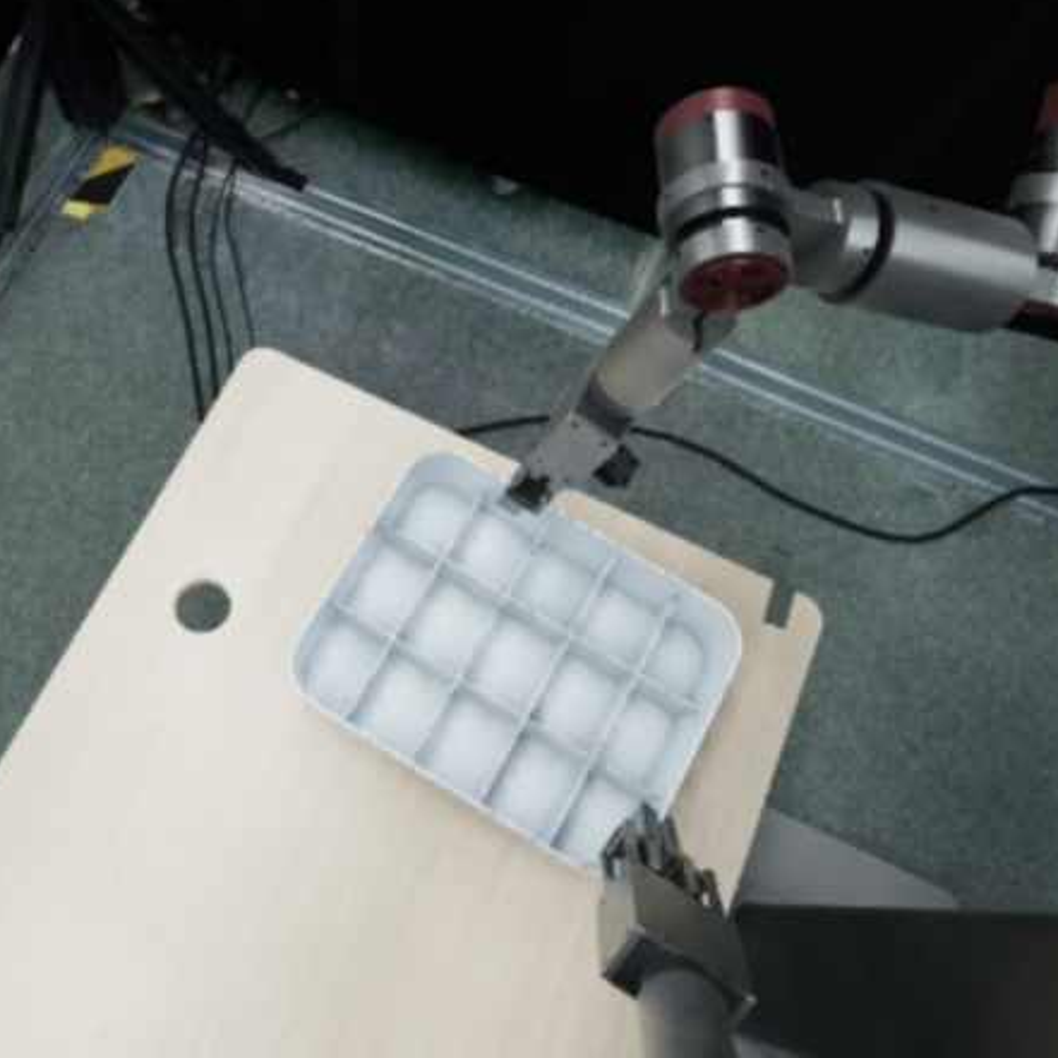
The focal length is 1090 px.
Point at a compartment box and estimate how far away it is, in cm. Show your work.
Pixel: (552, 656)
Opposite edges: (350, 552), (690, 762)
Size in pixels = √((690 − 350)² + (762 − 552)²) = 400 px
True size ≈ 32.1 cm
Distance from the camera = focal length × true size / size in pixels = 1090 × 32.1 / 400 = 87.5 cm
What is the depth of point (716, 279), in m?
0.582
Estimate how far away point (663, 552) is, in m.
1.013
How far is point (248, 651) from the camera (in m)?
0.946
